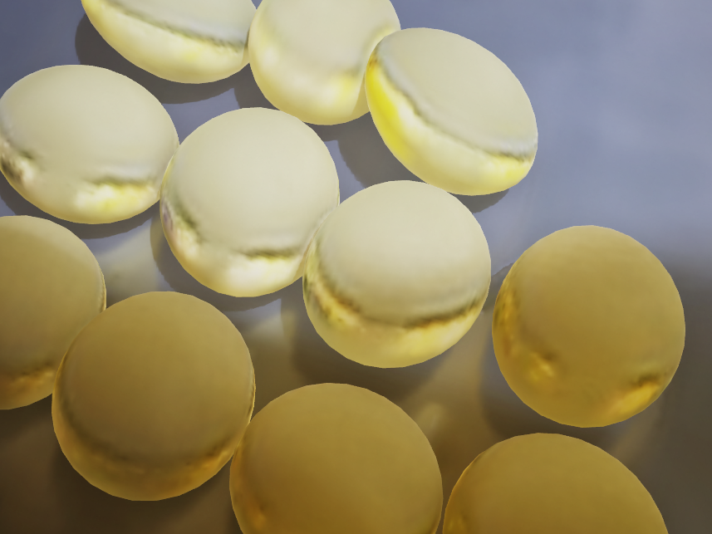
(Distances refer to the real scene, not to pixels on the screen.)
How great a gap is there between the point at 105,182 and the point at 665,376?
0.432 feet

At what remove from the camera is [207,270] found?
0.185 meters

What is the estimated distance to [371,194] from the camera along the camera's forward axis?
0.182 meters

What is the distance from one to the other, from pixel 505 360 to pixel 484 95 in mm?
61

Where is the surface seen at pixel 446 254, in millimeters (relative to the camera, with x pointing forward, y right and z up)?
(174, 19, 3)

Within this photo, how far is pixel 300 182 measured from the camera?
18.6cm

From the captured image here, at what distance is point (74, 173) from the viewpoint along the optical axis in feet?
0.627

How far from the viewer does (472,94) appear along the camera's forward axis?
18.6cm

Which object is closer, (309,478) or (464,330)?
(309,478)

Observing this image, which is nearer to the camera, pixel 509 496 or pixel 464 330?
pixel 509 496

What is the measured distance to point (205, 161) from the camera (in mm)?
185

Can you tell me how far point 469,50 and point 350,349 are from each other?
7.7cm

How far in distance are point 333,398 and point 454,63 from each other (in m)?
0.082

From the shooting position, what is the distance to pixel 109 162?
0.192 meters

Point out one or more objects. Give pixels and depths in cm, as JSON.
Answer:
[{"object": "small dough ball", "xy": [70, 131], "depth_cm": 19.1}]

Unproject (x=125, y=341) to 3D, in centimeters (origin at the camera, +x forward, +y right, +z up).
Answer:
(16.7, -4.6, -1.5)

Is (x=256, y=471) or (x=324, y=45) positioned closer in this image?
(x=256, y=471)

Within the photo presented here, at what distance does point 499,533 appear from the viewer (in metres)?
0.151
